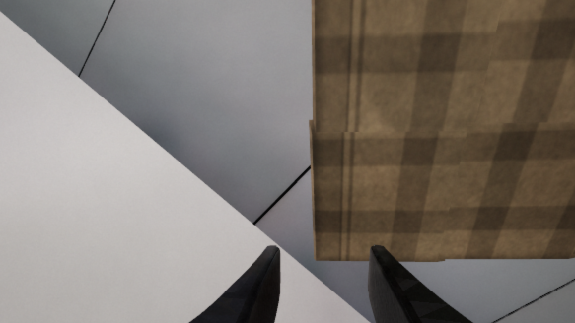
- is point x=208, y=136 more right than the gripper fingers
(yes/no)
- no
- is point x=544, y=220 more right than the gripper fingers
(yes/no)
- yes
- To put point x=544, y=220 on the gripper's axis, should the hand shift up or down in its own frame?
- up
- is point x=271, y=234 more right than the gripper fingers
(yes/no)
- no
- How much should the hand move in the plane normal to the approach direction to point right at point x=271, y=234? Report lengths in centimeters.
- left: 9.1 cm and down: 21.6 cm
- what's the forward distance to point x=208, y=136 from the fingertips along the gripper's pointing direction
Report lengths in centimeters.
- roughly 36.2 cm
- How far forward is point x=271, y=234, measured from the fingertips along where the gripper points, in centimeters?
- roughly 37.1 cm
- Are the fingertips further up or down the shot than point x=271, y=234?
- down
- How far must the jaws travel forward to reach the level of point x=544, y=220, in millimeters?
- roughly 24 mm
